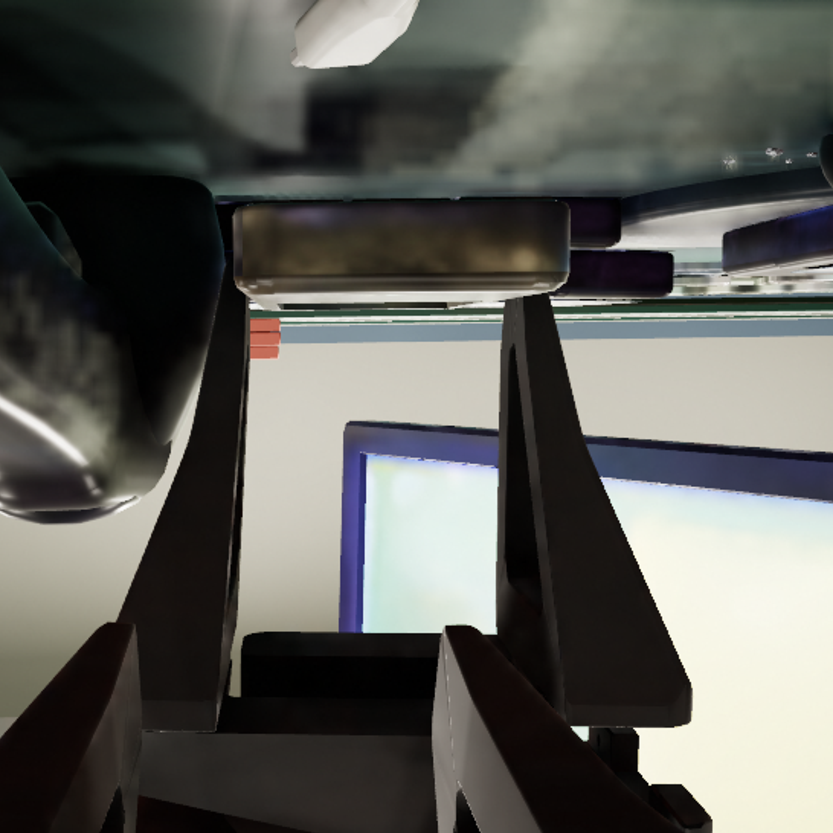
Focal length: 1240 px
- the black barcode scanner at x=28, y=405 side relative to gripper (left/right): Left
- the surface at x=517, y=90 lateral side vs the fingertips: Right
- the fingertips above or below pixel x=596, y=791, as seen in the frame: Above
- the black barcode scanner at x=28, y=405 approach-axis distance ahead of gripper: 3 inches
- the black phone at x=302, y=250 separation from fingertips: 3 inches
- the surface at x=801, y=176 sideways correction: Right by 5 inches
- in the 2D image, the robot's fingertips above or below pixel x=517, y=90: Below
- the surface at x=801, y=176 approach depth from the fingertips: 7 inches
